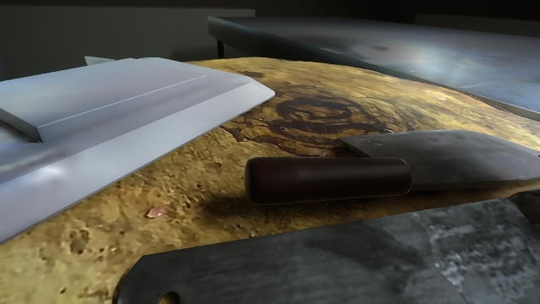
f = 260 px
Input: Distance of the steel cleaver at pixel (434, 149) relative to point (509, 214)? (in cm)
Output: 9.3 cm
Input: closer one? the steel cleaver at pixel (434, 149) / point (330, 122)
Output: The steel cleaver at pixel (434, 149)
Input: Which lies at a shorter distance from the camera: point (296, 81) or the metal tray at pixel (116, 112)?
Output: The metal tray at pixel (116, 112)
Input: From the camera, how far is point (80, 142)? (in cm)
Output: 19.3 cm
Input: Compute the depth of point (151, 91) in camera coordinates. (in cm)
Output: 25.3 cm
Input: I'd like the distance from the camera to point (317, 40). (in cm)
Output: 102.8 cm
